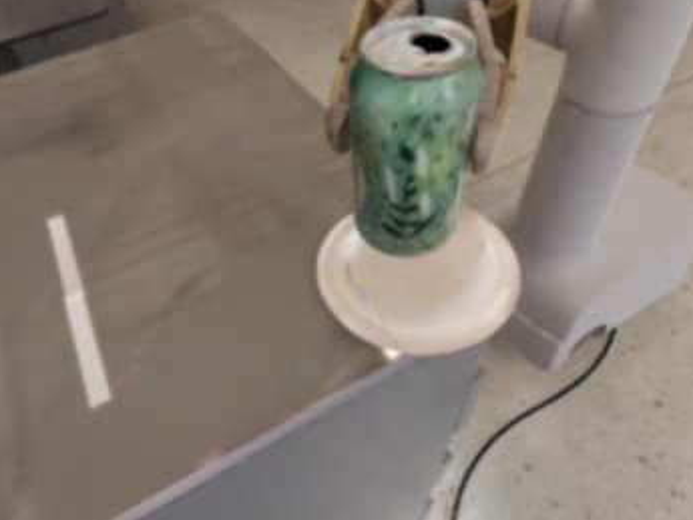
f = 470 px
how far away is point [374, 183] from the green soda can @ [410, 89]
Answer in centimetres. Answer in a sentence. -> Between the green soda can @ [410, 89] and point [374, 183], the distance is 5.7 centimeters.
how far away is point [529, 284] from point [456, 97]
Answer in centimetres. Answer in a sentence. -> Between point [456, 97] and point [529, 284], the distance is 96.2 centimeters.
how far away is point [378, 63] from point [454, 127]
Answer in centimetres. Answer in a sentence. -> Between point [454, 127] and point [378, 63], the distance is 4.7 centimeters.
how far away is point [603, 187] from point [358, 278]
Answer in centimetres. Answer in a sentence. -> Between point [358, 278] and point [603, 187], the distance is 75.6 centimeters.
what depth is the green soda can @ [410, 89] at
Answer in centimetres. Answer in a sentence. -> Seen from the camera, the green soda can @ [410, 89] lies at a depth of 21.2 centimeters.
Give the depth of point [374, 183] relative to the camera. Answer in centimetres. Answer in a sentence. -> In this image, the depth of point [374, 183] is roughly 25.5 centimeters.
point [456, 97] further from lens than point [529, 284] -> no
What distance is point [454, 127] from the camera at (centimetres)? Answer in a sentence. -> Along the camera's viewing axis, point [454, 127] is 22.6 centimeters out.
